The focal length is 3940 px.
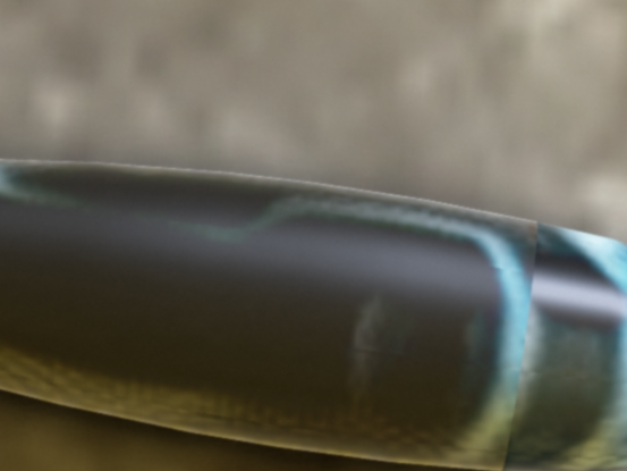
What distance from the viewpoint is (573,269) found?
17.37 inches

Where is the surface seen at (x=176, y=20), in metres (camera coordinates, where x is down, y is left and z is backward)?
(-0.026, 0.016, -0.474)

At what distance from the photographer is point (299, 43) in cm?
47.4

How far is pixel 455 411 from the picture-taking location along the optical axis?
1.441 ft

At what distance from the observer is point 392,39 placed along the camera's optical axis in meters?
0.475

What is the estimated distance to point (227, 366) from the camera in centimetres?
43.9

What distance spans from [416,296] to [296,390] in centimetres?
1.7

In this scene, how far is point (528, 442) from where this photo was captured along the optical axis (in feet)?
1.449

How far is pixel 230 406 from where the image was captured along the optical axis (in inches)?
17.40

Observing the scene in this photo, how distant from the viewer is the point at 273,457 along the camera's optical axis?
463 mm

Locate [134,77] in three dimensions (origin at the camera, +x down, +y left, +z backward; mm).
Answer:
(-19, 21, -472)

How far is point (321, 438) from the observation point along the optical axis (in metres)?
0.445

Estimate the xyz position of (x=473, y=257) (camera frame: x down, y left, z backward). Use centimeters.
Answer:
(0.2, -1.8, -44.0)
